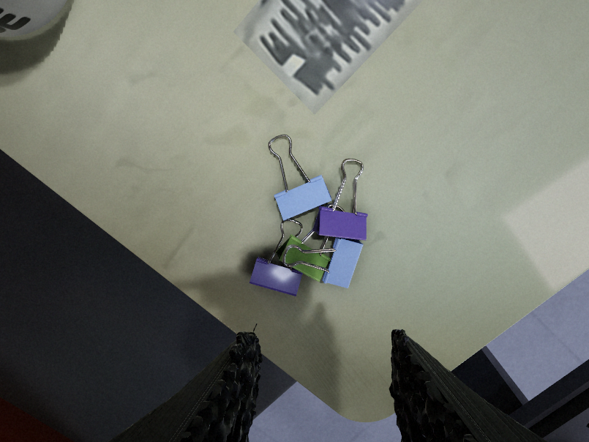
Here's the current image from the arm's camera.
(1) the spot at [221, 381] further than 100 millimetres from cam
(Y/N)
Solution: N
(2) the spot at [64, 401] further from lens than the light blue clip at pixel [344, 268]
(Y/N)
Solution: Y
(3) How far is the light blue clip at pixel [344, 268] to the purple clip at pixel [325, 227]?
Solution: roughly 33 millimetres
